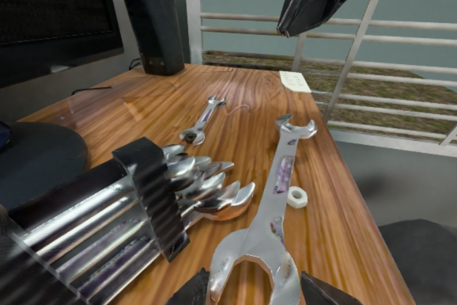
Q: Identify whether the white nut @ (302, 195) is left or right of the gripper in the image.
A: Right
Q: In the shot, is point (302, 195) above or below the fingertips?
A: Above
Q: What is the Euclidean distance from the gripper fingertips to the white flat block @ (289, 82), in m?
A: About 0.359 m
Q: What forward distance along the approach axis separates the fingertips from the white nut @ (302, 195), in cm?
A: About 6.7 cm
